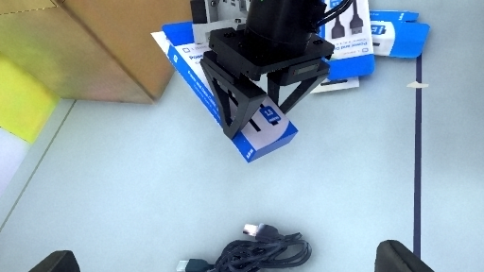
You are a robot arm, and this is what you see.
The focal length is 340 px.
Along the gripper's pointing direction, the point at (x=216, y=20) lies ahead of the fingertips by 0.289 meters.
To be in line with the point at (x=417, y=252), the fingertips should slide 0.172 meters to the right.
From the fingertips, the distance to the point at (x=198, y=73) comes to 0.279 meters.
